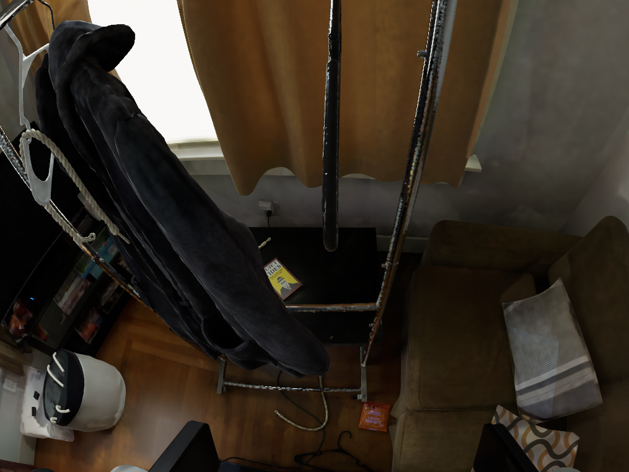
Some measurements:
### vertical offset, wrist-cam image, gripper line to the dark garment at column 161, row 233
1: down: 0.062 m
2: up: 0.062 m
2

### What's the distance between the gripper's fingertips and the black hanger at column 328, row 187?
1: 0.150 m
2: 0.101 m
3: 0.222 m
2

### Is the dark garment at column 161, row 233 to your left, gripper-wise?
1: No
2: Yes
2

